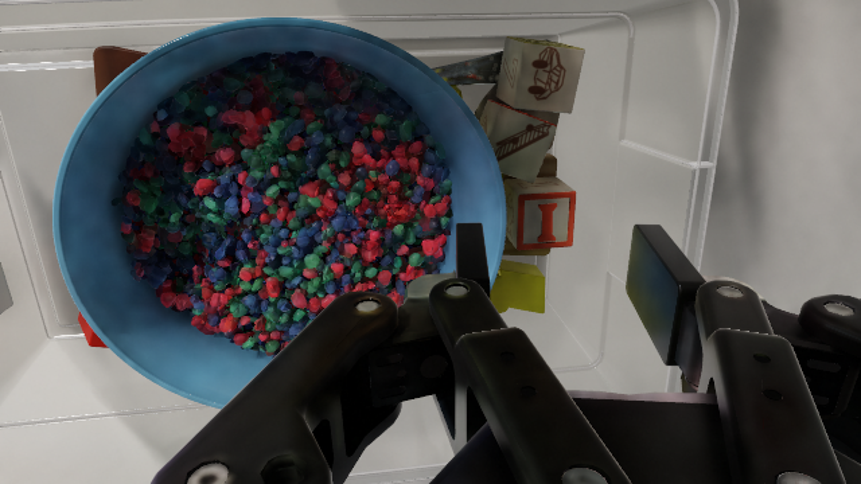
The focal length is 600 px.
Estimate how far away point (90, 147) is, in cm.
21.5
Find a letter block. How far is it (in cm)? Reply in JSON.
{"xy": [538, 84], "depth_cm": 27.5}
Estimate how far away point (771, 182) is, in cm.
35.6
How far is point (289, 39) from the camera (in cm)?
22.0
